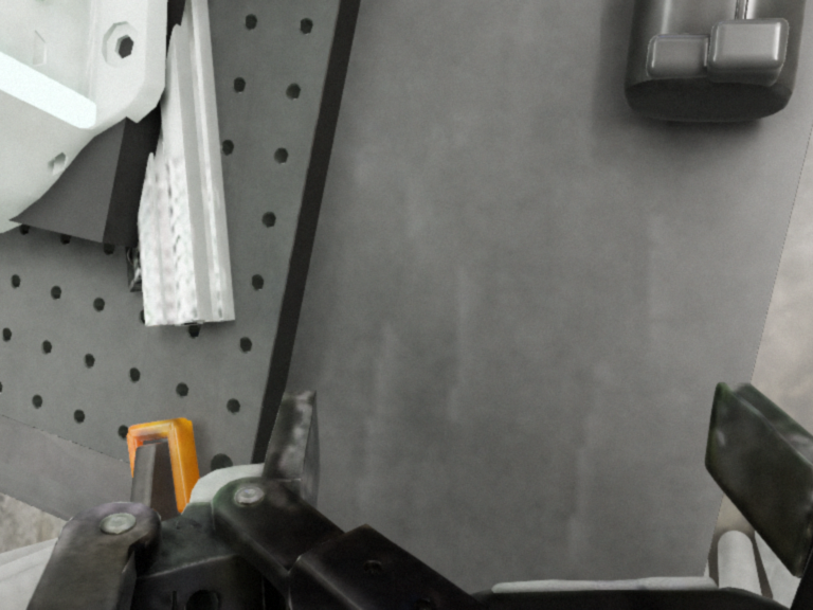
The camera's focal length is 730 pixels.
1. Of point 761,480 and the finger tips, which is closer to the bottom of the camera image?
point 761,480
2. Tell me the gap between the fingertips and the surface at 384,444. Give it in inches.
4.7 inches
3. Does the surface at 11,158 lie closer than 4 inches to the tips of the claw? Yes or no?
no
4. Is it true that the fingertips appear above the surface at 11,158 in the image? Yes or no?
no
